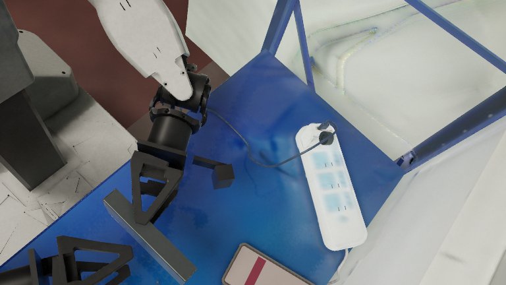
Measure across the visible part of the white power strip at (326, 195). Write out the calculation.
Physical span ≈ 8.0 cm
Edge pixels: (312, 200), (353, 187)
Span in pixels = √((353 − 312)² + (200 − 187)²) = 43 px
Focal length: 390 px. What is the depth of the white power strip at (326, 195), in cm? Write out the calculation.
Depth = focal length × physical span ÷ span in pixels = 390 × 8.0 ÷ 43 = 72.6 cm
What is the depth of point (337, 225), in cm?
69.2
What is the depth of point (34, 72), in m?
1.04
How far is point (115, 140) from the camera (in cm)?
118.5
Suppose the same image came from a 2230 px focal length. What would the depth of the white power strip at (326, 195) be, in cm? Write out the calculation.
Depth = focal length × physical span ÷ span in pixels = 2230 × 8.0 ÷ 43 = 414.9 cm
